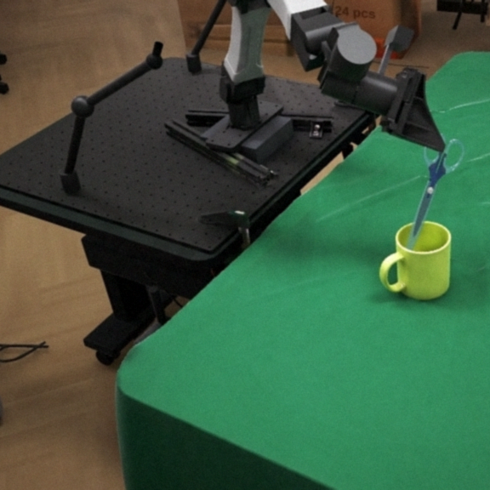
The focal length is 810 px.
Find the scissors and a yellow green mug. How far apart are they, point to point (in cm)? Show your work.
Scissors: at (432, 168), depth ≈ 124.0 cm
Yellow green mug: at (420, 269), depth ≈ 125.6 cm
Gap across the image ≈ 15.4 cm
Depth gap = 125.6 − 124.0 = 1.6 cm
Distance = √(gap across the image² + depth gap²) = √(15.4² + 1.6²) = 15.5 cm
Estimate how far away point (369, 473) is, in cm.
103.2
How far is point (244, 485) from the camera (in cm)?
113.5
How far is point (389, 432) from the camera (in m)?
1.083
